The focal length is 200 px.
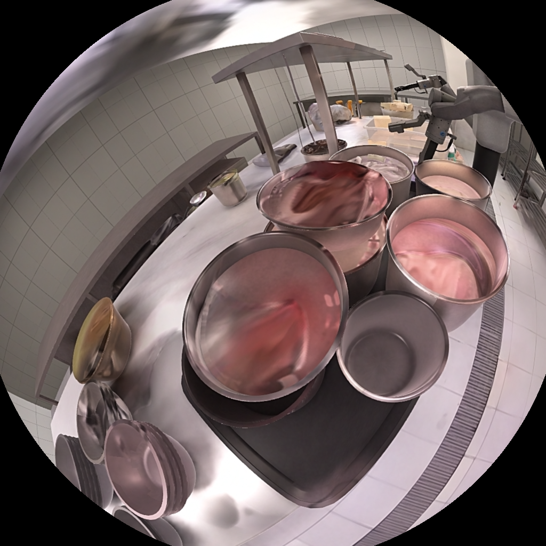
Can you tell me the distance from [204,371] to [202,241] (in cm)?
53.0

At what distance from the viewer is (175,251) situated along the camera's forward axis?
67.9 cm

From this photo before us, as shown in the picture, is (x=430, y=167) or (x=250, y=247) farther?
(x=430, y=167)

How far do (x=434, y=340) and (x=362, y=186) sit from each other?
0.788ft

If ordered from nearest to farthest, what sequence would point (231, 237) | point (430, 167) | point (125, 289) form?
point (430, 167)
point (231, 237)
point (125, 289)

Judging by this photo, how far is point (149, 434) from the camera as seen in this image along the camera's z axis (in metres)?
0.205

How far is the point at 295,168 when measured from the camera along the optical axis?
13.64 inches

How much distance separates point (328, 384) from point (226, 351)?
177 millimetres

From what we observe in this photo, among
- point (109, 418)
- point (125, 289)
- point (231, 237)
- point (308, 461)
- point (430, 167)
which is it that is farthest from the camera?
point (125, 289)

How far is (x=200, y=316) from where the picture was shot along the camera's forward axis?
0.258 m

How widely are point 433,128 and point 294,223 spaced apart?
47.6 cm

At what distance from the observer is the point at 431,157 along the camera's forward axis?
0.363 meters

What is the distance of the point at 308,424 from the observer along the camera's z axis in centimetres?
24.6

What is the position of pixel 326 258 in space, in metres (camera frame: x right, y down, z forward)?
(0.059, -0.016, 0.216)

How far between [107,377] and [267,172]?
0.965 metres

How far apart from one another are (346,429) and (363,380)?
8.2cm

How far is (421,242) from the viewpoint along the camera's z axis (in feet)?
0.860

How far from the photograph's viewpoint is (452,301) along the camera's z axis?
0.155m

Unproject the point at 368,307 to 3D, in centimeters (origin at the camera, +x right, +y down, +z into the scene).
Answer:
(12.4, 4.5, 23.8)

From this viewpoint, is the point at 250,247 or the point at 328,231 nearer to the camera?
the point at 328,231

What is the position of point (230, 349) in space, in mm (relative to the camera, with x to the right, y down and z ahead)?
(-48, 86, 212)

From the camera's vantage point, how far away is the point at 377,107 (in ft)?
3.752

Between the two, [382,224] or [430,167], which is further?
[430,167]
